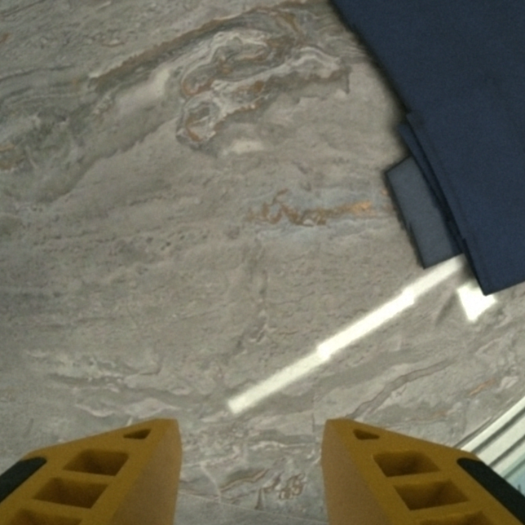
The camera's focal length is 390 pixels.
Seen from the gripper's frame, the fingertips reach the point at x=413, y=77 by moving 0.093 m right, 0.108 m up and 0.159 m forward.
With respect to the fingers, the point at x=507, y=124 is located on the right.
The axial distance from the jaws to the point at x=507, y=124 is 0.158 m.
Aiming the end effector at the point at x=507, y=124 requires, in the camera image, a move up.
